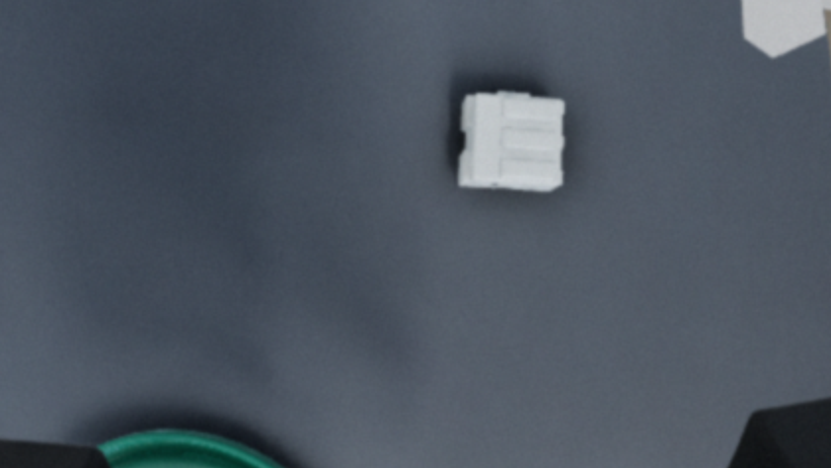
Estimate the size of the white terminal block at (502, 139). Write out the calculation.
True span ≈ 2.5 cm
Endpoints: (465, 138), (564, 143)
Apparent span = sqrt((564 - 465)^2 + (143 - 138)^2) = 99 px
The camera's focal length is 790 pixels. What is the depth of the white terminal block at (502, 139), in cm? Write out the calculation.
Depth = focal length * true span / apparent span = 790 * 2.5 / 99 = 19.9 cm
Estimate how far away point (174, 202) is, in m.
0.201
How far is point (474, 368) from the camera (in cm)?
19.7
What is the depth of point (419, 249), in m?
0.203
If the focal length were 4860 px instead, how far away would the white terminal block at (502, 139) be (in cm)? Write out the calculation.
Depth = focal length * true span / apparent span = 4860 * 2.5 / 99 = 122.7 cm
